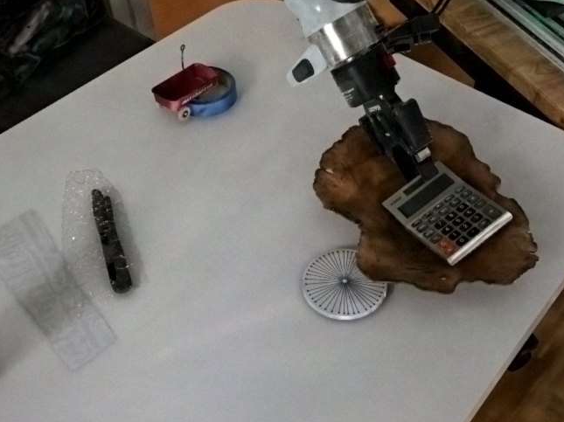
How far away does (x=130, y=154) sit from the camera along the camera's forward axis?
3.529 feet

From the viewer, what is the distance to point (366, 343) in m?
0.849

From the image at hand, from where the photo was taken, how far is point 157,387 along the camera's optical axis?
0.824m

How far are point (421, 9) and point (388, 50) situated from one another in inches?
16.21

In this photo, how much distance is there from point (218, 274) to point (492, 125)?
1.556 ft

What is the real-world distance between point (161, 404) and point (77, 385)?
3.75 inches

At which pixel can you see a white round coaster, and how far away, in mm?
(328, 274), 906 mm

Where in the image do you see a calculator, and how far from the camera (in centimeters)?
[421, 204], 94.5 centimeters

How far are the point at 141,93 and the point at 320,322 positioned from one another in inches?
19.80

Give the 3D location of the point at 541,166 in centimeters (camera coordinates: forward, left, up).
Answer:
(103.4, -36.7, 6.3)

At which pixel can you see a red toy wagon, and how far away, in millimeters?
[181, 93], 1120 millimeters

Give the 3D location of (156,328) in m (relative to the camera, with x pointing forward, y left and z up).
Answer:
(0.875, 0.142, -0.133)

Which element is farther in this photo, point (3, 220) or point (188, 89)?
point (188, 89)

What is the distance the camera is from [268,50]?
1.239 m

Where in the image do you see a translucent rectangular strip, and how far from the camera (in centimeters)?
[35,277], 92.9 centimeters

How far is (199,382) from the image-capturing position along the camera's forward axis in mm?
826

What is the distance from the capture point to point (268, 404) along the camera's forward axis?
804 mm

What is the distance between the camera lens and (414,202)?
3.119 ft

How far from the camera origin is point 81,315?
88.9 centimetres

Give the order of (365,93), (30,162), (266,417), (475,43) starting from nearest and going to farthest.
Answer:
(266,417)
(365,93)
(30,162)
(475,43)

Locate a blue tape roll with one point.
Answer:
(229, 101)

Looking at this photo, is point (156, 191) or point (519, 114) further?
point (519, 114)

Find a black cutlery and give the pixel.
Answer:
(88, 256)
